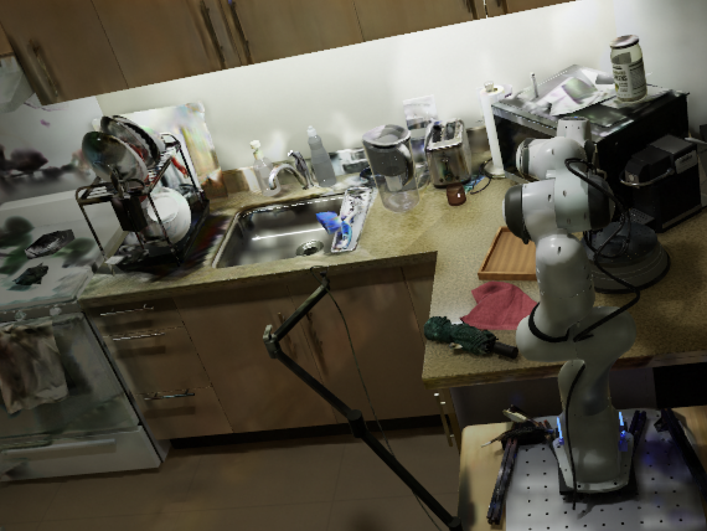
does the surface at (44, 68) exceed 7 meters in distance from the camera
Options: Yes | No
No
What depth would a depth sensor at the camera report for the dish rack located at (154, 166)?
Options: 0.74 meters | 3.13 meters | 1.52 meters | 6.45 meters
3.13 meters
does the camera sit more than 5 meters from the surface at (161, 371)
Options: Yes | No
No
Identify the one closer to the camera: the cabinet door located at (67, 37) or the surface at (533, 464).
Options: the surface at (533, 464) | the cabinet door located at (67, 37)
the surface at (533, 464)
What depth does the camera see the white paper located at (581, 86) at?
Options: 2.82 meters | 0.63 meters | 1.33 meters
2.82 meters
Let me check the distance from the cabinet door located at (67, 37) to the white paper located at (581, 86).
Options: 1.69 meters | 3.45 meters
1.69 meters
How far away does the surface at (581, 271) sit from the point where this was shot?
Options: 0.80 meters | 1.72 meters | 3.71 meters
1.72 meters
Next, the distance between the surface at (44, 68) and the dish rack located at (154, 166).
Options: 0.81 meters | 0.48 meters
0.48 meters
